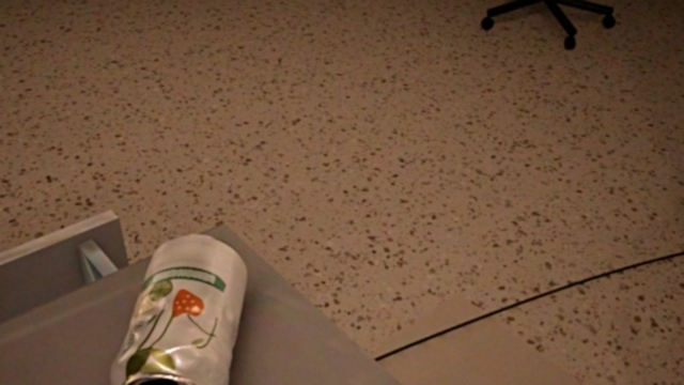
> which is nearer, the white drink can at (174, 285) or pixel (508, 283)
the white drink can at (174, 285)
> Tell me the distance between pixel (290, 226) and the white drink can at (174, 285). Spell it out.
one hundred forty-eight centimetres
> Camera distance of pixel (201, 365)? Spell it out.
thirty-eight centimetres
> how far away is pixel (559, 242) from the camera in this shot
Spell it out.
one hundred ninety-one centimetres
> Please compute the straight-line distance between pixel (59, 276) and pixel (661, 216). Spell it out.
one hundred eighty-one centimetres
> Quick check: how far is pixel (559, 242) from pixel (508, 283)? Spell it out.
twenty-five centimetres
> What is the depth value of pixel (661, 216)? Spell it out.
two hundred four centimetres
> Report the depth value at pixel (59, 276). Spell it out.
seventy-three centimetres
